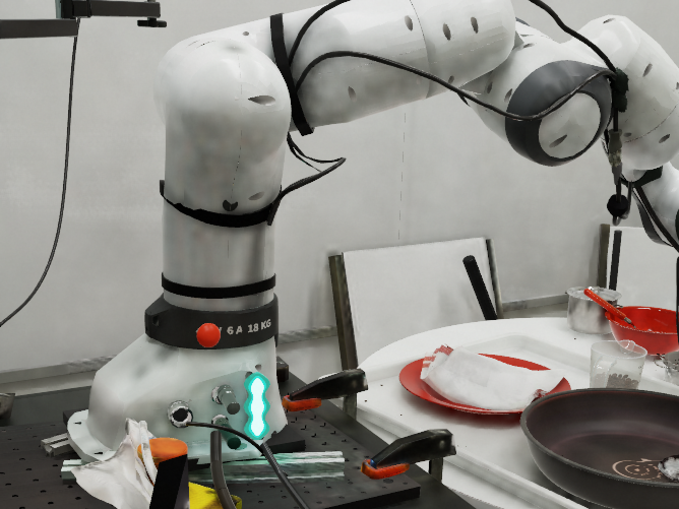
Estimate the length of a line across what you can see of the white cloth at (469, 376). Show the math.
Actual size ≈ 18.7 cm
Endpoints: (423, 366), (545, 394)
Size in the image = √((545 − 423)² + (394 − 366)²) = 125 px
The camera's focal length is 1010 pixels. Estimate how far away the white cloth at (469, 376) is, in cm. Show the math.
Distance = focal length × actual size / size in the image = 1010 × 18.7 / 125 = 151.1 cm
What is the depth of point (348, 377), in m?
1.223
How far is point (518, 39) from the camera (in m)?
1.009
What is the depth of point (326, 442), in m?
1.119
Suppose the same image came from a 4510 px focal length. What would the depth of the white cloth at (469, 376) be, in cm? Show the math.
Distance = focal length × actual size / size in the image = 4510 × 18.7 / 125 = 674.7 cm
